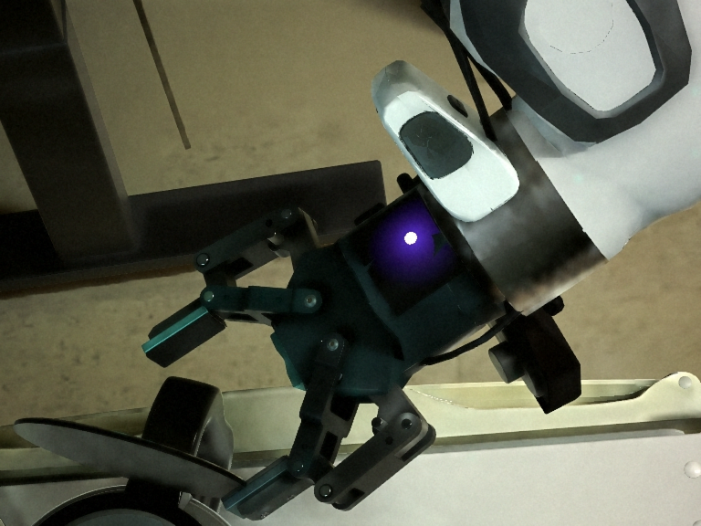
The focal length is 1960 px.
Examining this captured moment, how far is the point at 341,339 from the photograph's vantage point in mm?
912

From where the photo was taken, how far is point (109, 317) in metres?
2.099

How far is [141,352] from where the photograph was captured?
81.99 inches

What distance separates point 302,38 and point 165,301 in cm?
35.0

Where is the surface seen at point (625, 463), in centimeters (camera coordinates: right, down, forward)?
(16.3, 11.8, 115.8)

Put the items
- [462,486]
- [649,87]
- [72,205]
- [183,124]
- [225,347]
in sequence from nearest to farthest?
[649,87] → [462,486] → [183,124] → [72,205] → [225,347]

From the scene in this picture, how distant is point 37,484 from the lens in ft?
3.817

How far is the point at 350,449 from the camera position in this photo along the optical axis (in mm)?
1178

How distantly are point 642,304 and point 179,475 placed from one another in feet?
4.011

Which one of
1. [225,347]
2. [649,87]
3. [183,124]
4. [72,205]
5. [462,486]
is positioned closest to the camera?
[649,87]

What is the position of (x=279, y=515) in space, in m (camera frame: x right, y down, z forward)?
(-0.042, 0.148, 1.152)

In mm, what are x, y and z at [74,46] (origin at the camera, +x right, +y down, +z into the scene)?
(-240, -188, 1703)

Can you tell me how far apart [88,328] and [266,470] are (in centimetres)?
120.2

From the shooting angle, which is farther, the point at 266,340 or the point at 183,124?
the point at 266,340

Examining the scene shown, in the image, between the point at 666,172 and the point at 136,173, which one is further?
the point at 136,173

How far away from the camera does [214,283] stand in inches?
37.89

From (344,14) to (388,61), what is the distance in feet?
0.260

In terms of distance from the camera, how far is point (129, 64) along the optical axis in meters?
2.216

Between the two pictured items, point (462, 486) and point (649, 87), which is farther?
point (462, 486)

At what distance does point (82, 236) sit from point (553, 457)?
943 mm

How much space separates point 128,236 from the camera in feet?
6.634

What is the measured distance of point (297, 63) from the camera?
221.2cm

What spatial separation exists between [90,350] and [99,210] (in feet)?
0.646
